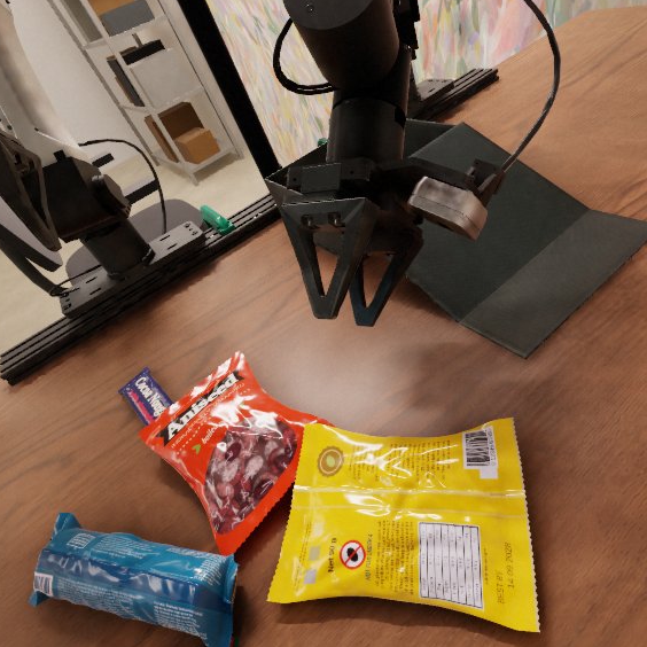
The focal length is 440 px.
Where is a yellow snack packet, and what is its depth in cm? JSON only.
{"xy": [414, 546], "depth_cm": 25.6}
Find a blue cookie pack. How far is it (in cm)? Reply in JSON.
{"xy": [139, 586], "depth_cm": 27.2}
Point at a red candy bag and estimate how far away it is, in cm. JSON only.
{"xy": [233, 414], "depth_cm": 36.6}
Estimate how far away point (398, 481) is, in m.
0.278
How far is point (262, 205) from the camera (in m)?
0.678
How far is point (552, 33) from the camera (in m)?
0.324
